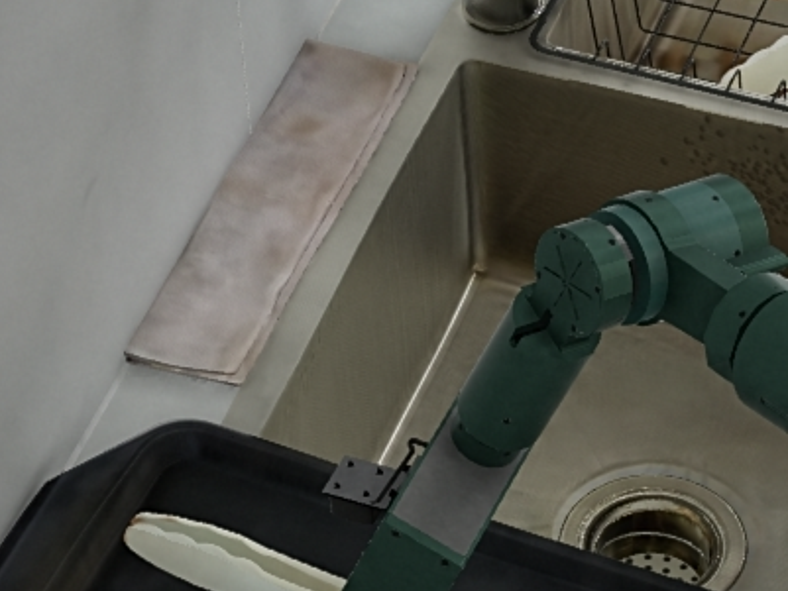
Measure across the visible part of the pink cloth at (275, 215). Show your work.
True size ≈ 7.2 cm
Edges: (220, 184), (322, 242)
Apparent size = sqrt((322 - 220)^2 + (242 - 184)^2) = 117 px
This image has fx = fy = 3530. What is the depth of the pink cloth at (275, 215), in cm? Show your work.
Depth = focal length * true size / apparent size = 3530 * 7.2 / 117 = 217.2 cm
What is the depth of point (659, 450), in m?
2.160
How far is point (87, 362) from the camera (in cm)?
194.5
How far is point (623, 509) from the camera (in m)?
2.142
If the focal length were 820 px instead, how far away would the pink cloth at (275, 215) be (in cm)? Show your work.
Depth = focal length * true size / apparent size = 820 * 7.2 / 117 = 50.5 cm
